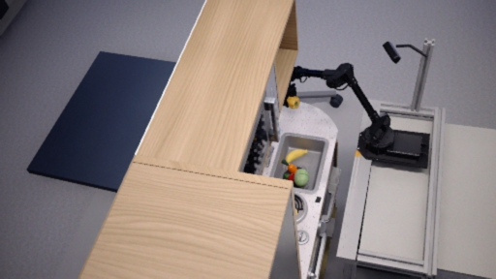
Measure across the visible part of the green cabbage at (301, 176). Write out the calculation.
True size ≈ 7.0 cm
Edges: (301, 168), (301, 186)
Apparent size = 186 - 168 = 18 px
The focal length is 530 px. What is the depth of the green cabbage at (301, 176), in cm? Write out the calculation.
Distance from the camera = focal length * true size / apparent size = 530 * 7.0 / 18 = 206.1 cm
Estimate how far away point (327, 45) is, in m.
3.150
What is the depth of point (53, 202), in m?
2.718
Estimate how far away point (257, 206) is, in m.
1.155
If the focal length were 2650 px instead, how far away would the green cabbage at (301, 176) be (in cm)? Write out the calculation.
Distance from the camera = focal length * true size / apparent size = 2650 * 7.0 / 18 = 1030.6 cm
